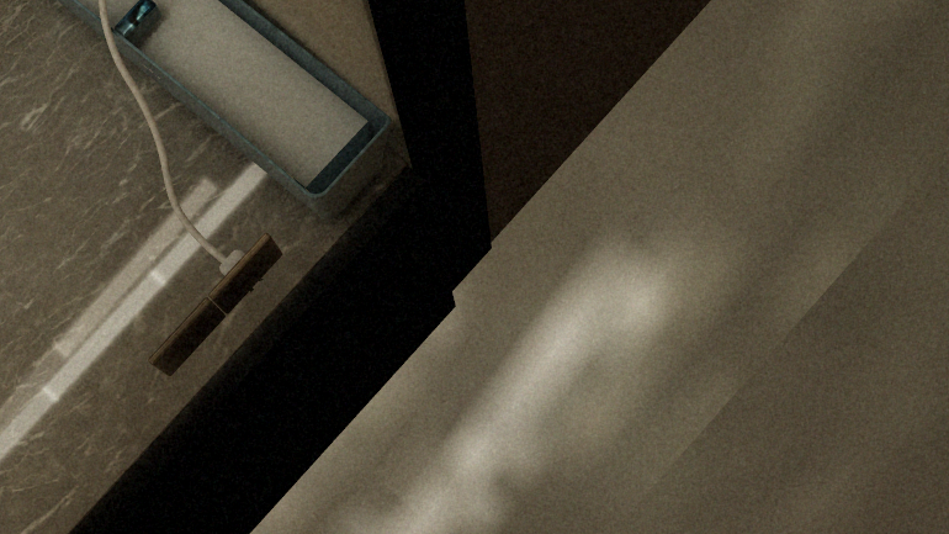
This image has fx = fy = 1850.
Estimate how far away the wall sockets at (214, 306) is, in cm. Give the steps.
Actual span ≈ 17.2 cm
Edge pixels: (157, 369), (274, 242)
Span in the image = √((274 − 157)² + (369 − 242)²) = 173 px
Distance from the camera = focal length × actual span / span in the image = 1850 × 17.2 / 173 = 183.9 cm
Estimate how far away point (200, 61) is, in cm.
197.9
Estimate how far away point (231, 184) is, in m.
2.09
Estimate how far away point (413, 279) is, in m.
2.43
